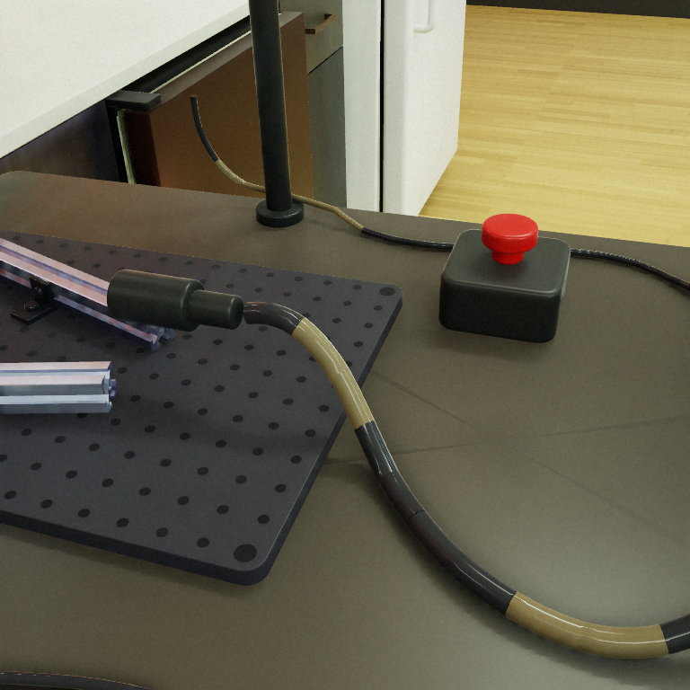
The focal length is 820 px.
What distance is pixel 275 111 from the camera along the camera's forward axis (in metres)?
0.73

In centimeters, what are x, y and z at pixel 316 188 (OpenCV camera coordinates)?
(-6.9, -38.4, 200.5)

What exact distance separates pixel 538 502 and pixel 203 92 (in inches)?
38.93

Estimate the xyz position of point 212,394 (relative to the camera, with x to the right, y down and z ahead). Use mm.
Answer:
(-90, 34, 557)

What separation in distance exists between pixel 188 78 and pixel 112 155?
19.1 centimetres

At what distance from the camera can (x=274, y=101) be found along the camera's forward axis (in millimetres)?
723

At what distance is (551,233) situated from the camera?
2.482ft

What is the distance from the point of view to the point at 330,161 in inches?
81.30

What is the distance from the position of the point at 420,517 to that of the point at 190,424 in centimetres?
16.7

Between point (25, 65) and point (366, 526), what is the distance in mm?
1003

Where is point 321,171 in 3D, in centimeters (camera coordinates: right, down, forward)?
(-5.9, -42.8, 201.4)

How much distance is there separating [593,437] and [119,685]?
31.9 centimetres

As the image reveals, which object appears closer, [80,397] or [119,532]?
[119,532]

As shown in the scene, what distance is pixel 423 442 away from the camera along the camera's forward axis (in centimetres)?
53.0

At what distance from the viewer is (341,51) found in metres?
2.01

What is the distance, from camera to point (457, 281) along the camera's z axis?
0.61 metres

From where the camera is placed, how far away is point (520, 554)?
1.484ft

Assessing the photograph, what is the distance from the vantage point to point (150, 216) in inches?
31.96

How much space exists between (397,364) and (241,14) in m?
1.09

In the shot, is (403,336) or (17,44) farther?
(17,44)

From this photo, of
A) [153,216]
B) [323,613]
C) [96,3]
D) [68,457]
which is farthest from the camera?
[96,3]

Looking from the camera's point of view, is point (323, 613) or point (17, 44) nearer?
point (323, 613)

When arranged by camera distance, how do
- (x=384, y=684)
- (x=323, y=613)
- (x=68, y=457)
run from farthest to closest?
(x=68, y=457) → (x=323, y=613) → (x=384, y=684)
